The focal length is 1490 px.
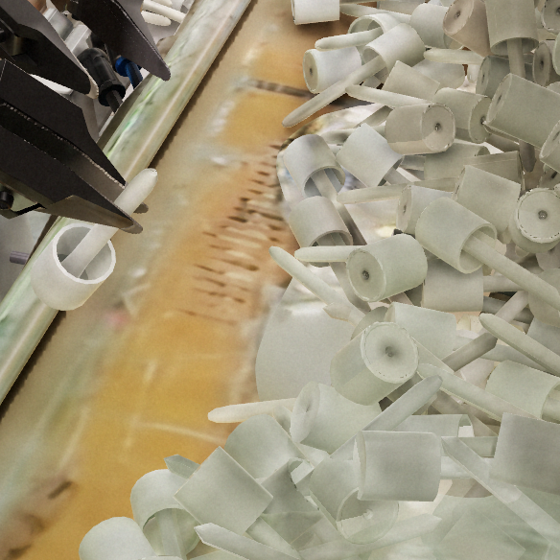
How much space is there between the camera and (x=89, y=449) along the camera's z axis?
0.51m

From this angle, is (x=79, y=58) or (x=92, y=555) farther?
(x=79, y=58)

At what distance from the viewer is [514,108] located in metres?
0.50

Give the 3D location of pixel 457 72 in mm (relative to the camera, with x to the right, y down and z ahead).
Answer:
(79, -92, 663)

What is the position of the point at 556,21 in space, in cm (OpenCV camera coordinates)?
(11.5, -10.8, 62.0)

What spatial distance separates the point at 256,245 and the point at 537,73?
0.13 m

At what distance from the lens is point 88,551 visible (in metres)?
0.43

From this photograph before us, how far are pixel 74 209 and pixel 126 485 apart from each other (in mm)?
131

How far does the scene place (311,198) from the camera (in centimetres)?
58.3

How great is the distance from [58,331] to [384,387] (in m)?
0.16

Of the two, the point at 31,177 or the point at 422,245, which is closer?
the point at 31,177

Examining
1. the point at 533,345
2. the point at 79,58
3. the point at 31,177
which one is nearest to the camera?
the point at 31,177

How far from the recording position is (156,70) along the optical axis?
1.734 ft

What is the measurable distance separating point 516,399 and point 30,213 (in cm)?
30.8

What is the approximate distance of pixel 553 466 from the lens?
0.40m

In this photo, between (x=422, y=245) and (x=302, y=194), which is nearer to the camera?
(x=422, y=245)

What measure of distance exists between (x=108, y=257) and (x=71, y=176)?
0.06 m

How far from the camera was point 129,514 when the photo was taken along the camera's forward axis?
48.7 cm

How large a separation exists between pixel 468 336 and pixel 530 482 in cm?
10.7

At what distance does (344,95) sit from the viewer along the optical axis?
0.67 meters

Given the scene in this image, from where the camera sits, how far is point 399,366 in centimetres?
43.5

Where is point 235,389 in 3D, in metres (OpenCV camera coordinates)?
(-0.016, 0.039, 0.533)

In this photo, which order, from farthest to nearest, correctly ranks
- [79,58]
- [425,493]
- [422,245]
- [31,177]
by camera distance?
[79,58], [422,245], [425,493], [31,177]
